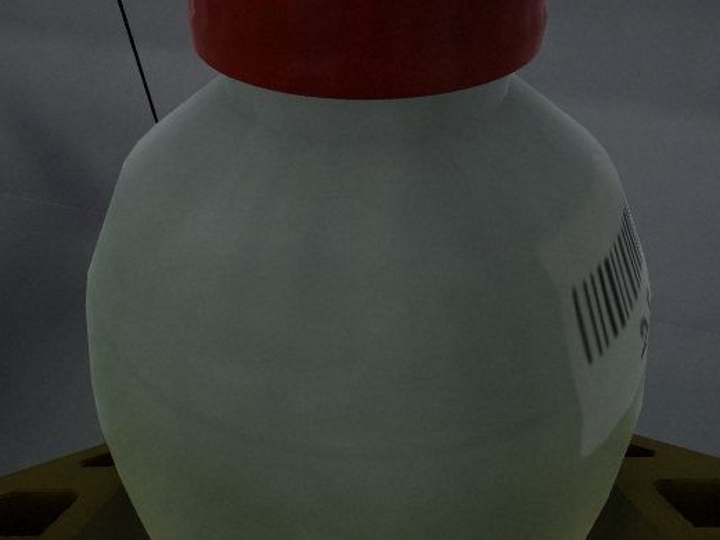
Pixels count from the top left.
proximity winner point (x=526, y=317) vs point (x=94, y=503): point (x=526, y=317)
proximity winner point (x=373, y=389) vs point (x=119, y=537): point (x=373, y=389)
point (x=495, y=132) camera range: 0.042m
measured depth of point (x=115, y=421): 0.048m
point (x=202, y=189) camera depth: 0.042m
Euclidean point (x=94, y=503)–point (x=115, y=421): 0.028m
measured distance point (x=119, y=537) to point (x=495, y=132): 0.066m
